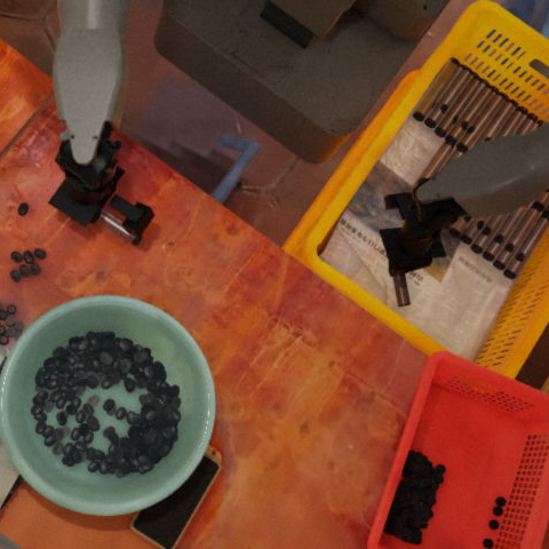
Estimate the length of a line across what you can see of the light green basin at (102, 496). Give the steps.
Real size ≈ 30.8 cm
Edge pixels: (105, 295), (105, 515)
Size in pixels = 515 - 295 = 220 px
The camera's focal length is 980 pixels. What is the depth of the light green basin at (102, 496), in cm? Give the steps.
Depth = focal length × real size / size in pixels = 980 × 30.8 / 220 = 137.2 cm
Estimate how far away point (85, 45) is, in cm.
125.3
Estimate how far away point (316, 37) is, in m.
2.107
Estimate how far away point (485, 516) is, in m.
1.495
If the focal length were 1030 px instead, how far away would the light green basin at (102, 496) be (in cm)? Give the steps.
Depth = focal length × real size / size in pixels = 1030 × 30.8 / 220 = 144.2 cm
